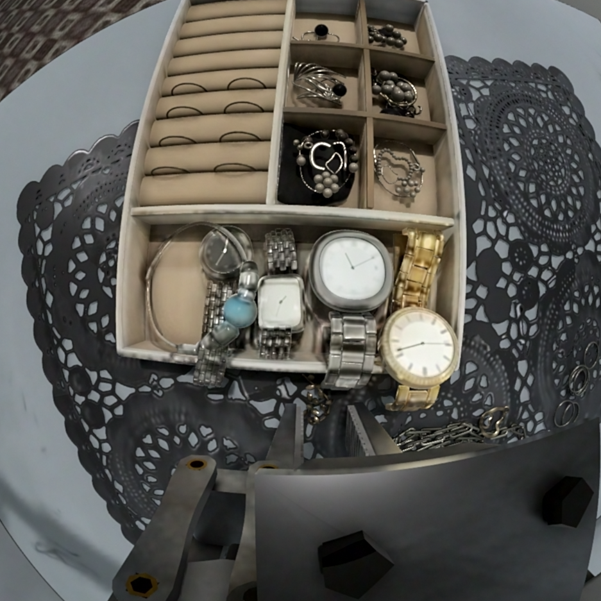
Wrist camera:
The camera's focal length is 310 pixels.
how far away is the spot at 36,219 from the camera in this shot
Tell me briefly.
Its depth is about 14.5 centimeters.
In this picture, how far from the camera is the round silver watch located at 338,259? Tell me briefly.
Approximately 12.8 centimeters.
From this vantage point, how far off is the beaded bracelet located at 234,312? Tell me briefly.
11.6 centimeters, roughly.
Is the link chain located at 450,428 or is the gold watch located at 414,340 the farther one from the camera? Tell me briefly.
The link chain is deeper.
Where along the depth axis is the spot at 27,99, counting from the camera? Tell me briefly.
I'd say 14.1 centimeters.
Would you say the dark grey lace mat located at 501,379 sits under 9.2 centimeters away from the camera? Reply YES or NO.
NO.
